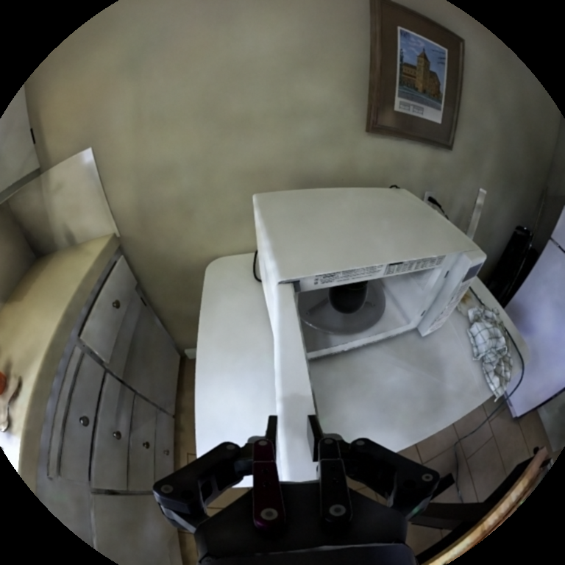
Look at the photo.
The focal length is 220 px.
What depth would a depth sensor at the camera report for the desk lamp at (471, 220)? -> about 0.63 meters
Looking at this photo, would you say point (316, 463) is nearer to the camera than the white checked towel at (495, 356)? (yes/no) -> yes
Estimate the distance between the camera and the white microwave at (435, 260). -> about 0.39 meters
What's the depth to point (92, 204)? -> about 0.59 meters
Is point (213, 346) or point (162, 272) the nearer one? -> point (213, 346)
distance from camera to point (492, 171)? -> about 0.77 meters
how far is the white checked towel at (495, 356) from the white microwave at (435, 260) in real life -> about 0.48 meters
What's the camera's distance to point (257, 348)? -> about 0.59 meters
